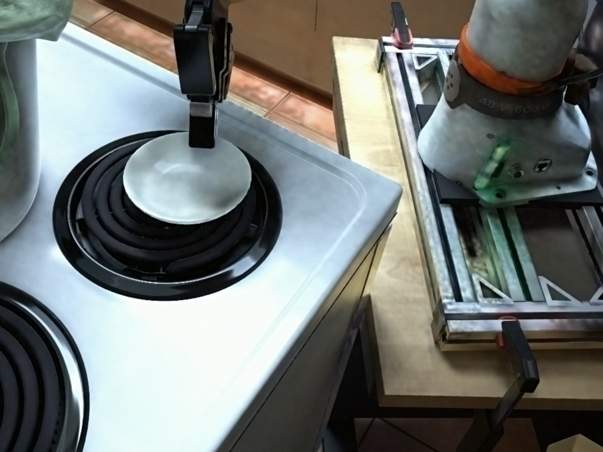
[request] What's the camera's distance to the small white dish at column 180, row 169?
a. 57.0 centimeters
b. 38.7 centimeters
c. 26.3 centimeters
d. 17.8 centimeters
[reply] a
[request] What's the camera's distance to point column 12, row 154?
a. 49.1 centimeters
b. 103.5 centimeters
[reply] a
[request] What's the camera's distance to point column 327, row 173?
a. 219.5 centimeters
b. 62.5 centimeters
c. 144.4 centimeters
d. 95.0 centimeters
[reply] b
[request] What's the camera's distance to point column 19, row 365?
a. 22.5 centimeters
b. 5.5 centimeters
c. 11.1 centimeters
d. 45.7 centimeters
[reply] d
